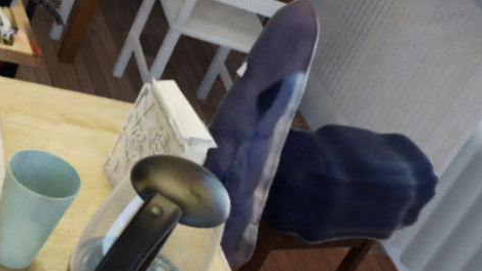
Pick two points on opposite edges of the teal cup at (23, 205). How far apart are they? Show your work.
Actual size: about 7.5 cm
Edges: (1, 190), (55, 227)
Size in pixels = sqrt((55 - 1)^2 + (227 - 190)^2) = 65 px
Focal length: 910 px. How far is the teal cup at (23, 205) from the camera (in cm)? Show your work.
Depth = focal length * actual size / size in pixels = 910 * 7.5 / 65 = 105.0 cm
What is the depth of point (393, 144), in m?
2.392
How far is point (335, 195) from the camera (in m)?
2.186
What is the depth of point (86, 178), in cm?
129.6
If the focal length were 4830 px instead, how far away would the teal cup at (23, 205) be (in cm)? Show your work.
Depth = focal length * actual size / size in pixels = 4830 * 7.5 / 65 = 557.3 cm
